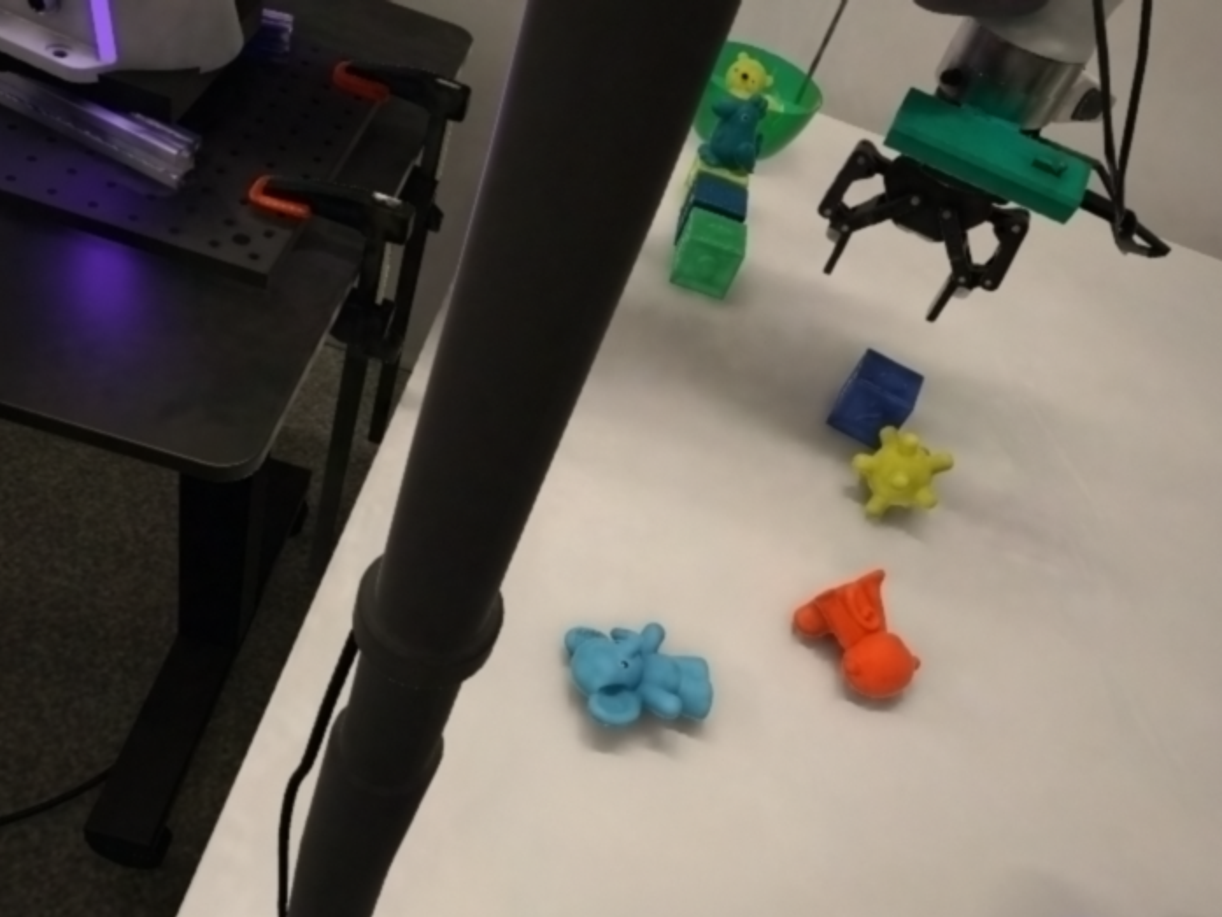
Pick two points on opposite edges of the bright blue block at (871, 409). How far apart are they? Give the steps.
True size: about 7.4 cm
Endpoints: (856, 439), (896, 363)
Size in the image = sqrt((896 - 856)^2 + (439 - 363)^2) = 86 px
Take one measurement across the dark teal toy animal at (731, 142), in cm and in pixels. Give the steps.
True size: about 7.0 cm
Endpoints: (727, 170), (738, 96)
Size in the image = sqrt((738 - 727)^2 + (170 - 96)^2) = 75 px
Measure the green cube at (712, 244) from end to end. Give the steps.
True size: about 7.4 cm
Endpoints: (696, 291), (722, 216)
Size in the image = sqrt((722 - 696)^2 + (291 - 216)^2) = 79 px
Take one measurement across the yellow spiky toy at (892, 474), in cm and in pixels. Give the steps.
True size: about 6.6 cm
Endpoints: (853, 458), (934, 493)
Size in the image = sqrt((934 - 853)^2 + (493 - 458)^2) = 88 px
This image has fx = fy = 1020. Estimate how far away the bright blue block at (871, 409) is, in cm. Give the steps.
Depth = focal length * true size / size in the image = 1020 * 7.4 / 86 = 87.8 cm
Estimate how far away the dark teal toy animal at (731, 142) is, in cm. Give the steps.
Depth = focal length * true size / size in the image = 1020 * 7.0 / 75 = 95.2 cm
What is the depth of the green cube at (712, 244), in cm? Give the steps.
Depth = focal length * true size / size in the image = 1020 * 7.4 / 79 = 95.5 cm
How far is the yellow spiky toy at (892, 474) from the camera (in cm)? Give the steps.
Depth = focal length * true size / size in the image = 1020 * 6.6 / 88 = 76.5 cm
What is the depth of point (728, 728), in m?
0.649
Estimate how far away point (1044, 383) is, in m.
1.025
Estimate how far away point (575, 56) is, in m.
0.118
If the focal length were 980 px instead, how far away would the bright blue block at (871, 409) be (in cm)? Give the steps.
Depth = focal length * true size / size in the image = 980 * 7.4 / 86 = 84.3 cm
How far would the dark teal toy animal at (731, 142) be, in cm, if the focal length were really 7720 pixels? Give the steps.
Depth = focal length * true size / size in the image = 7720 * 7.0 / 75 = 720.5 cm
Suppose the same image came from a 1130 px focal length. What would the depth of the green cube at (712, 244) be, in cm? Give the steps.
Depth = focal length * true size / size in the image = 1130 * 7.4 / 79 = 105.8 cm
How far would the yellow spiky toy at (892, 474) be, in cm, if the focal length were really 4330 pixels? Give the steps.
Depth = focal length * true size / size in the image = 4330 * 6.6 / 88 = 324.8 cm
